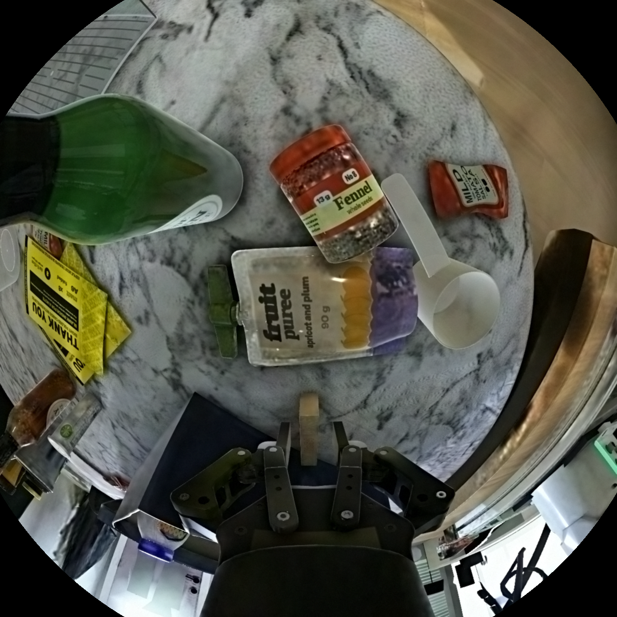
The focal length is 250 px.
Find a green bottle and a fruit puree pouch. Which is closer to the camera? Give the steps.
Green bottle: at (150, 180), depth ≈ 4.9 cm
Fruit puree pouch: at (330, 319), depth ≈ 14.0 cm
Compare the depths: 4.9 < 14.0
Closer to the camera: green bottle
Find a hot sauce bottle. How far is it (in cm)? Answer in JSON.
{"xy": [56, 401], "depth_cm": 16.8}
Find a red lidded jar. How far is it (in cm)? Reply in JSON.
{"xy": [334, 191], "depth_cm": 9.6}
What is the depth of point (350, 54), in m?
0.095
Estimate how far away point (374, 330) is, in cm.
14.1
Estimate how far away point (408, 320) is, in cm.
13.6
